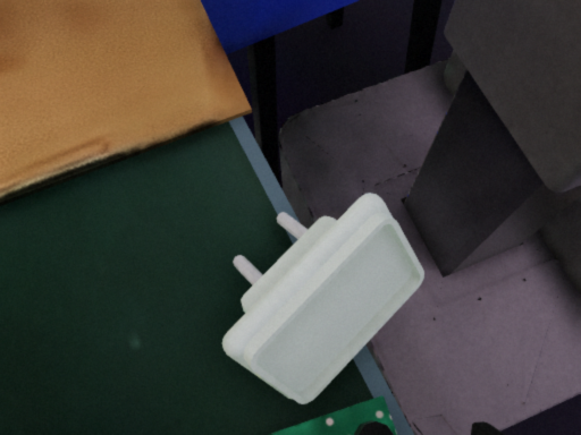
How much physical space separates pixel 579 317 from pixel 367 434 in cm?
61.9

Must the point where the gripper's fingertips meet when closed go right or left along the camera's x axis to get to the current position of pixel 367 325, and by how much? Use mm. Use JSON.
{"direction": "right", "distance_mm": 20}

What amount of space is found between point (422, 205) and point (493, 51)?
29.3 cm

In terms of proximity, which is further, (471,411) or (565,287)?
(565,287)

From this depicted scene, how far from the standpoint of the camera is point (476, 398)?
0.591 meters

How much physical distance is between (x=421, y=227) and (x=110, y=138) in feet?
1.800

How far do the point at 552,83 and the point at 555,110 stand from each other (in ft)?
0.058

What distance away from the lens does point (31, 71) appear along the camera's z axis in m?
0.173

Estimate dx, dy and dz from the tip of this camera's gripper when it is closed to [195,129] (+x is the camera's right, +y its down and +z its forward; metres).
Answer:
(-0.031, -0.080, 0.055)

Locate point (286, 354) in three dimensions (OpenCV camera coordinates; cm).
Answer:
(-0.1, 3.2, 11.6)

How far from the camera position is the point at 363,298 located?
0.405 feet

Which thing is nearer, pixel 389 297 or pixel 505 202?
pixel 389 297

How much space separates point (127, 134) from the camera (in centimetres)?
16.2

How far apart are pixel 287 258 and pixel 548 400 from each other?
0.592m

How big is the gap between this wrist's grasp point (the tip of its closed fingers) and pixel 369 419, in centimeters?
2.9

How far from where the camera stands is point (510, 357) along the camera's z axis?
1.994ft

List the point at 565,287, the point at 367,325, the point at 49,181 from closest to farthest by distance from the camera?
the point at 367,325 < the point at 49,181 < the point at 565,287

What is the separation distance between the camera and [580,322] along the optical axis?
0.622 m

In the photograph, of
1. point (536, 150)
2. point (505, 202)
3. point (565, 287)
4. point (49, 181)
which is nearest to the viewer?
point (49, 181)

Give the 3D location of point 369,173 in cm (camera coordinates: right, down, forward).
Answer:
(11.3, -6.2, 70.7)

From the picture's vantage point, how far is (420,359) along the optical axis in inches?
24.01

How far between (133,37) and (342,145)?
565 millimetres

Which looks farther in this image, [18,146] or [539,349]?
[539,349]

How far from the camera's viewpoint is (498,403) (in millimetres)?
589

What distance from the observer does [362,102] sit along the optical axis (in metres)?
0.753

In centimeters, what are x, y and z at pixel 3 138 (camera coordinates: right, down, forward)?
(-9.4, -2.6, 16.3)

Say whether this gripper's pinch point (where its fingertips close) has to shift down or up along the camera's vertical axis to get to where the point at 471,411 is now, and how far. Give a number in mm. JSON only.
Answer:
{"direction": "down", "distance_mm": 179}
